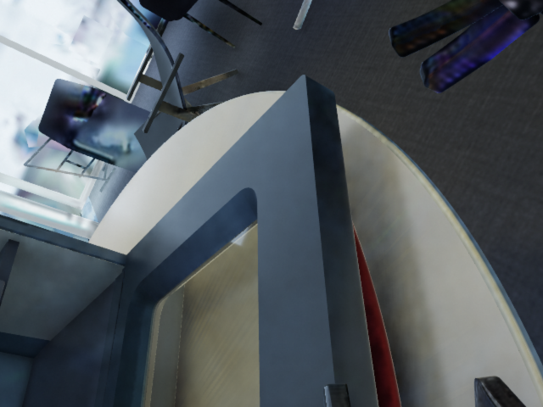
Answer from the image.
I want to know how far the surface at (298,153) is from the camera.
The depth is 0.280 metres.
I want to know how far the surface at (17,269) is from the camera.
The depth is 0.452 metres.
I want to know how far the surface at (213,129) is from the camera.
The depth is 0.550 metres.
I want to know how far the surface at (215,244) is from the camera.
The depth is 0.349 metres.
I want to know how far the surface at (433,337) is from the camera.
The depth is 0.238 metres.
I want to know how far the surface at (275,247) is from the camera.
The depth is 0.267 metres.
